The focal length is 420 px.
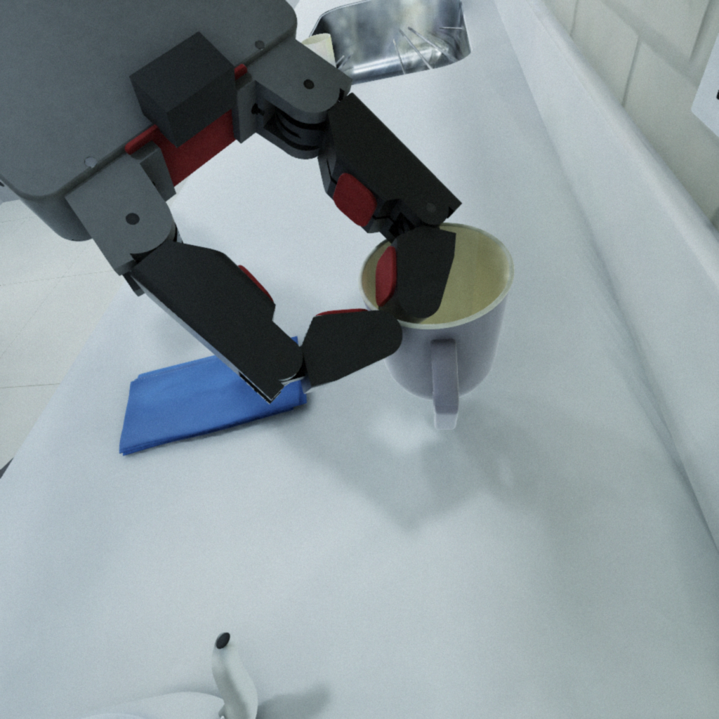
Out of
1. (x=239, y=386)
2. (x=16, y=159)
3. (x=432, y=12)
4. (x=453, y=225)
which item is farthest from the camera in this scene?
(x=432, y=12)

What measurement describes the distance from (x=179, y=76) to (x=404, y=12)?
151.8 centimetres

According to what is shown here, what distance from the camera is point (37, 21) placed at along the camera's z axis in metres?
0.20

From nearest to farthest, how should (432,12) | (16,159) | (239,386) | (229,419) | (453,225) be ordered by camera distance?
1. (16,159)
2. (453,225)
3. (229,419)
4. (239,386)
5. (432,12)

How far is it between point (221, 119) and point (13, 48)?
0.09 meters

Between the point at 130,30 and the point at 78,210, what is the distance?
0.10 meters

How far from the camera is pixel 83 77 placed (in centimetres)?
20.0

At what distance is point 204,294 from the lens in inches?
7.82

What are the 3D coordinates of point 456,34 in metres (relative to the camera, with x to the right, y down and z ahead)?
(0.285, -0.959, 1.232)

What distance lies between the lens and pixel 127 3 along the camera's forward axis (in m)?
0.21

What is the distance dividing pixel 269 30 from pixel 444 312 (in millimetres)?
211

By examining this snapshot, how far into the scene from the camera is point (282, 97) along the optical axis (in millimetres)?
225

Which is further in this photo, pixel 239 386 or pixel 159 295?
pixel 239 386

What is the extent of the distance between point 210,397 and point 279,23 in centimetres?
29.3

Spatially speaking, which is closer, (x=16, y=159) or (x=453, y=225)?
(x=16, y=159)

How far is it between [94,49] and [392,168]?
0.514 feet

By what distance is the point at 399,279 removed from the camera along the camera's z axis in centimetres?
22.5

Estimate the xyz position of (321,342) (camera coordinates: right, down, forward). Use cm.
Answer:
(-1.9, -0.9, 21.0)

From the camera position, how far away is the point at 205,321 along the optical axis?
7.74 inches

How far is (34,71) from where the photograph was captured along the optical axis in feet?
0.64

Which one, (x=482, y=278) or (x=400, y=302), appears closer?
(x=400, y=302)

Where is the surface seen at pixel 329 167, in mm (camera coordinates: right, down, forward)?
(-18, -113, 245)

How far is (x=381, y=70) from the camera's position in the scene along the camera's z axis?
55.86 inches
